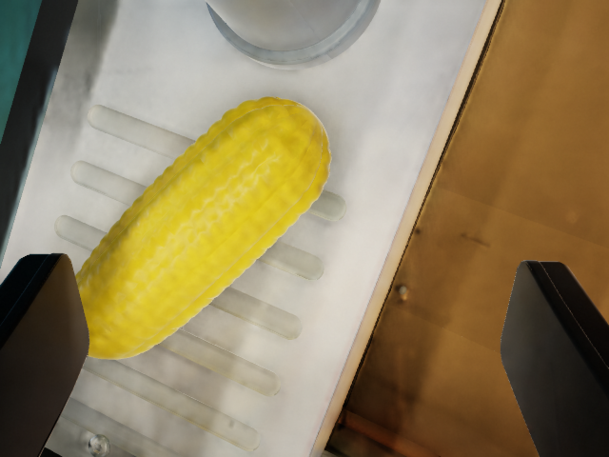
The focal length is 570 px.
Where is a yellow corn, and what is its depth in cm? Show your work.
Location: (226, 187)
Opposite edges: (151, 183), (240, 275)
Span in the image = √((240 − 151)² + (275 − 183)²) = 128 px
Real span ≈ 3.3 cm
Distance = focal length × real span ÷ span in the image = 570 × 3.3 ÷ 128 = 14.7 cm
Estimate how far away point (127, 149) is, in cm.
17.5
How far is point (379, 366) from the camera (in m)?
0.262
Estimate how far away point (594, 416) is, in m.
0.071
